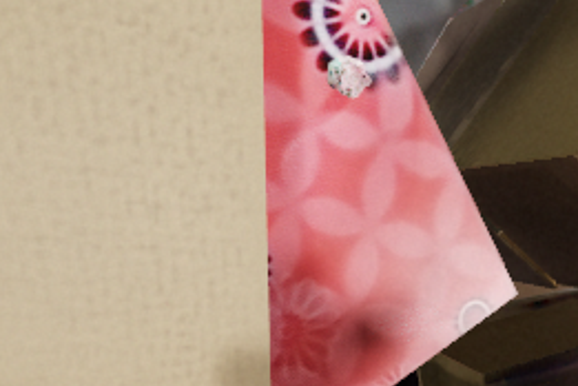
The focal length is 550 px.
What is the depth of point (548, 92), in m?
0.620
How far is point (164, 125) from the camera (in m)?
0.120
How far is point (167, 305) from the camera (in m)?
0.124
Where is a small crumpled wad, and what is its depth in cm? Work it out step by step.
Pixel: (353, 85)
Edge pixels: (328, 64), (365, 86)
Apparent size = sqrt((365 - 328)**2 + (86 - 64)**2) = 43 px
Actual size ~ 3.0 cm
Depth = focal length * actual size / apparent size = 550 * 3.0 / 43 = 38.4 cm
